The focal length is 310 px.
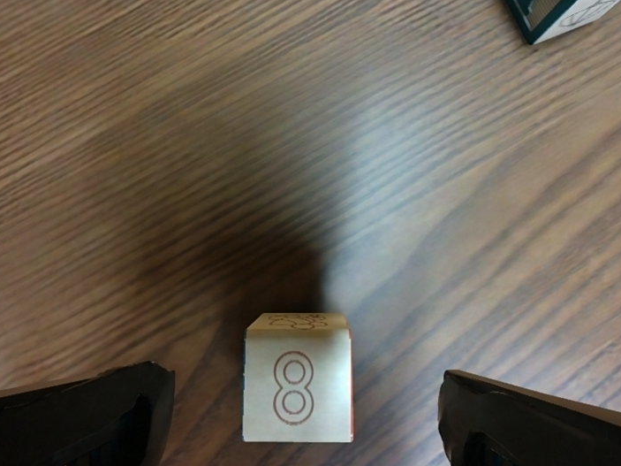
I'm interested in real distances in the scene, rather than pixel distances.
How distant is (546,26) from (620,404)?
141mm

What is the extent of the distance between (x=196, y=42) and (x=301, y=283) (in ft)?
0.358

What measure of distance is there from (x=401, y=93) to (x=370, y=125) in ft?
0.061

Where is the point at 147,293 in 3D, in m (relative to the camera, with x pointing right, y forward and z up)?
(-0.063, 0.119, -0.023)

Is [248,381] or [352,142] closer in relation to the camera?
[248,381]

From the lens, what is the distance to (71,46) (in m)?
0.129

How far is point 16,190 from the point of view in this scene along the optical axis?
0.125m

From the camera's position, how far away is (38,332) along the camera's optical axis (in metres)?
0.119

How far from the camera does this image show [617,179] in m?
0.117

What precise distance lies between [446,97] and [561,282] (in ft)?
0.274

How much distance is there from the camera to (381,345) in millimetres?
115

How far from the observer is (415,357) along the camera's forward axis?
114mm

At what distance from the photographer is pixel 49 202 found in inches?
4.87

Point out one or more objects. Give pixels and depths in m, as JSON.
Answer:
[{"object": "alphabet block", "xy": [293, 396], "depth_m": 0.085}]

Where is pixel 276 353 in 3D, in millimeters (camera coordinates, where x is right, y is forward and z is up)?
(-9, 86, -33)

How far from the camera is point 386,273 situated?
11.7cm
